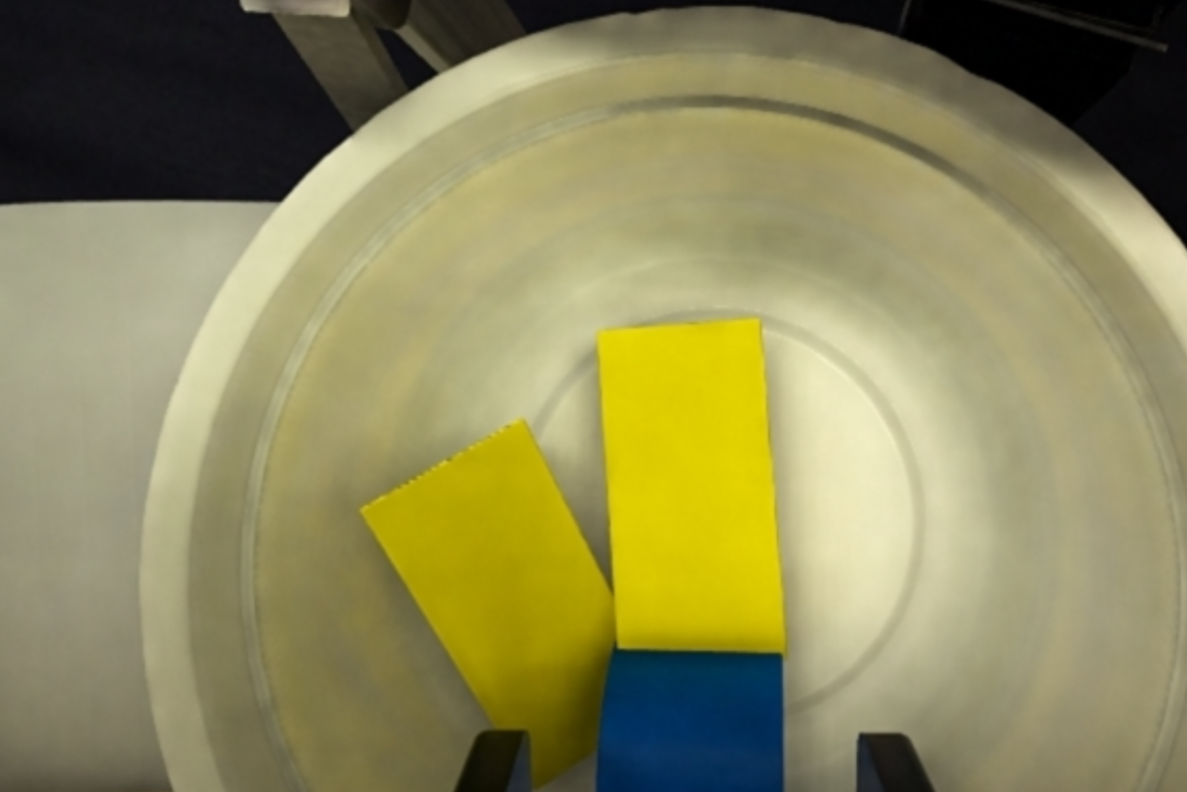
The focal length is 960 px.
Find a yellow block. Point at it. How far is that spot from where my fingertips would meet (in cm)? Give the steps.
Where the fingertips would meet: at (689, 785), depth ≈ 13.1 cm
Yellow block: at (689, 576), depth ≈ 16.8 cm
Ahead = object depth - fingertip depth = 16.8 - 13.1 = 3.7 cm
Right of the fingertips ≈ 0.1 cm
Down from the fingertips ≈ -1.8 cm
Distance = √(ahead² + right² + down²) = √(3.7² + 0.1² + (-1.8)²) = 4.1 cm
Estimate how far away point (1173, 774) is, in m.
0.12
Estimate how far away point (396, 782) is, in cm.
15.3
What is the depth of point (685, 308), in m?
0.19
